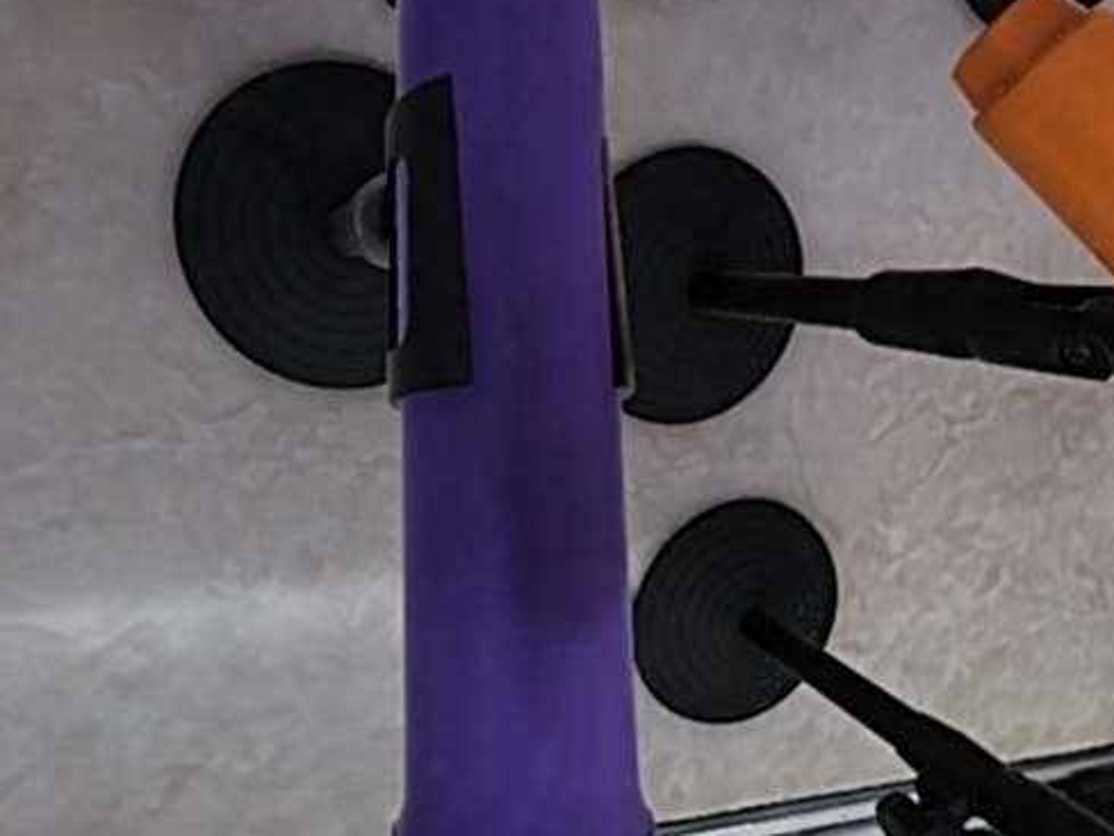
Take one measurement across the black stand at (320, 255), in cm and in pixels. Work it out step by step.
True span ≈ 11.3 cm
Edge pixels: (307, 62), (329, 389)
Apparent span = √((329 - 307)² + (389 - 62)²) = 328 px
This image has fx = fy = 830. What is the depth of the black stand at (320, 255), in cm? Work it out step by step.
Depth = focal length × true span / apparent span = 830 × 11.3 / 328 = 28.6 cm
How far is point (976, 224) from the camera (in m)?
0.41
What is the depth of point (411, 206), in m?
0.12
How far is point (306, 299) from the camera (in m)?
0.29
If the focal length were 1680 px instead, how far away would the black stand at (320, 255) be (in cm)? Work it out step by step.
Depth = focal length × true span / apparent span = 1680 × 11.3 / 328 = 57.9 cm
